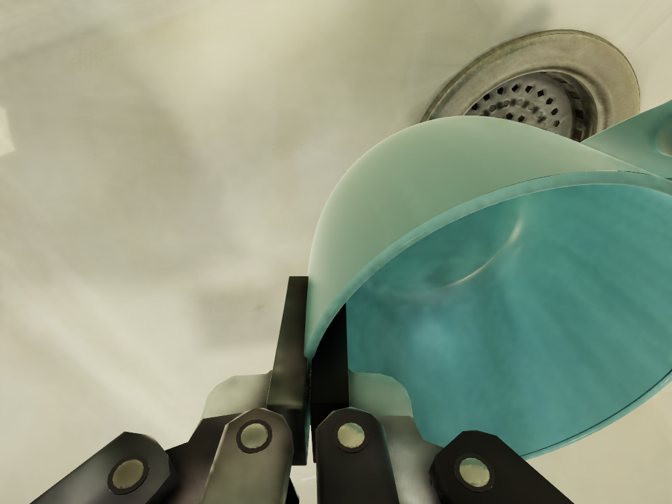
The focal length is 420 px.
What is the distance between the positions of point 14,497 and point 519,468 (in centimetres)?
21.6

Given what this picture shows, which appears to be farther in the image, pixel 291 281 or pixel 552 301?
pixel 552 301

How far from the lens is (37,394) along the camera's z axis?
0.205 meters

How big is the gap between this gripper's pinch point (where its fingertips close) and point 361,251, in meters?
0.039

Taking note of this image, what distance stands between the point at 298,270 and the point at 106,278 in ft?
0.325

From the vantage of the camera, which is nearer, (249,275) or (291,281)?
(291,281)

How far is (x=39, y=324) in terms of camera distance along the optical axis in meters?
0.206

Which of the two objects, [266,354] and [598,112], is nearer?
[598,112]

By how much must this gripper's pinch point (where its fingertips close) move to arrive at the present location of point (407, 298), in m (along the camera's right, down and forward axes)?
(0.033, 0.003, 0.052)

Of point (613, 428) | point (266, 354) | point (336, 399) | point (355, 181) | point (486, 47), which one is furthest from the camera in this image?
point (613, 428)

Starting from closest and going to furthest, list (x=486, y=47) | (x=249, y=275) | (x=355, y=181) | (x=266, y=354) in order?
(x=355, y=181) < (x=486, y=47) < (x=249, y=275) < (x=266, y=354)

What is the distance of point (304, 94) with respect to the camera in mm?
175

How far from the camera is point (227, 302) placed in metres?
0.240

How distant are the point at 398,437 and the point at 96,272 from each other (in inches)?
7.57

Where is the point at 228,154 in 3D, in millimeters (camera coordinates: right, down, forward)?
(-48, -43, 186)

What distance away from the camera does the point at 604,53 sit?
0.590ft

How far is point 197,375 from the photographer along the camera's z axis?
0.274 metres

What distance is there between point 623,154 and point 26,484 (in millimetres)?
254

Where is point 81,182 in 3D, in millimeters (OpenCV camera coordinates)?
(-111, -30, 182)

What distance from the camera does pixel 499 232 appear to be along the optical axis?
0.498 feet

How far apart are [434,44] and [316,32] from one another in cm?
4.9

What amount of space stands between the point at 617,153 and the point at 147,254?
199 millimetres

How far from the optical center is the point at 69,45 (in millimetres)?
148

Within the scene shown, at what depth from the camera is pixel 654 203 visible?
9.2cm

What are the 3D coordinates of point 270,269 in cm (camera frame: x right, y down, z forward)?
(-3.6, 1.0, 23.1)

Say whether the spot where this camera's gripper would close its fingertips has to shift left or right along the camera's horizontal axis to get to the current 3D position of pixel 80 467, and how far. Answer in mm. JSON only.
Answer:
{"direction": "left", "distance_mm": 34}

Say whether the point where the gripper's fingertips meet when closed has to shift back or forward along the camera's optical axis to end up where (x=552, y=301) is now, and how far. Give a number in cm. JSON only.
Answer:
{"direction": "forward", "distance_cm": 3.0}
